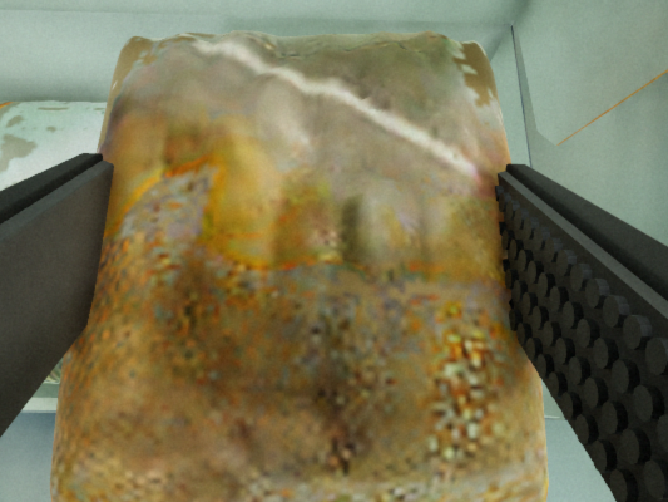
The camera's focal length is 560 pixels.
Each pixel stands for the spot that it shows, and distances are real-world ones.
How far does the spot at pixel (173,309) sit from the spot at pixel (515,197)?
About 5.4cm
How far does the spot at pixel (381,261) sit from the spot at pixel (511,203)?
About 2.2cm
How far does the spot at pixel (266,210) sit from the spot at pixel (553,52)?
About 8.3cm
